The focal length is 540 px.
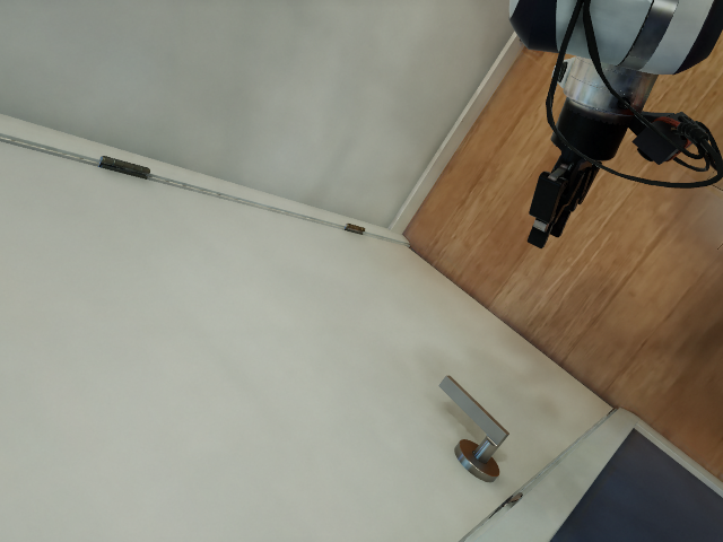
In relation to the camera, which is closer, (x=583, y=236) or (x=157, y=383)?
(x=157, y=383)

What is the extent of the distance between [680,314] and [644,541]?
0.80 metres

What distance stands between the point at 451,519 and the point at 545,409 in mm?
604

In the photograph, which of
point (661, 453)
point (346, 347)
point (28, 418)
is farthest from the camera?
point (661, 453)

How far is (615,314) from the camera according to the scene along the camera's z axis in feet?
4.98

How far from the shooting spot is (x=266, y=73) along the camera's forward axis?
1138mm

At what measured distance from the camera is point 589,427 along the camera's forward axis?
1.19m

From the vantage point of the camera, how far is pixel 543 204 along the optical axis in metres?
0.63

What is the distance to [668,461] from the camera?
1.30 m

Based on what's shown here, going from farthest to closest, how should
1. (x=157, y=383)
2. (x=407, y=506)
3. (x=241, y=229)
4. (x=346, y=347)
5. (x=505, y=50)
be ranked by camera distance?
(x=505, y=50) → (x=241, y=229) → (x=346, y=347) → (x=407, y=506) → (x=157, y=383)

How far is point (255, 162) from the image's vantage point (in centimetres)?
126.6

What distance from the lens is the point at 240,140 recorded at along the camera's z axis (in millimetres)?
1197

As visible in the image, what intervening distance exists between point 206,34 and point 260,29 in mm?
118

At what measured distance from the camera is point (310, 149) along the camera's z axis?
1.36 metres

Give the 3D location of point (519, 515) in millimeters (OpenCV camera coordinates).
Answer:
(193, 300, 663)

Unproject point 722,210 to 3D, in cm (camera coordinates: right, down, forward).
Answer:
(93.8, -15.7, 140.0)

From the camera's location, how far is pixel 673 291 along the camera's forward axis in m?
1.44

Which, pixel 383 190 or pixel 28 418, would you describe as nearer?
pixel 28 418

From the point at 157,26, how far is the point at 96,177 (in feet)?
0.93

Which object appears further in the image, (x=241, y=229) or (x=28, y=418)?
(x=241, y=229)

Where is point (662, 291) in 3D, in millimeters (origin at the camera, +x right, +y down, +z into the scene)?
(814, 56, 1459)

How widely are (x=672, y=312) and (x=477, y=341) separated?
57.5cm

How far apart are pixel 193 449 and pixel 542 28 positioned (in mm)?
481
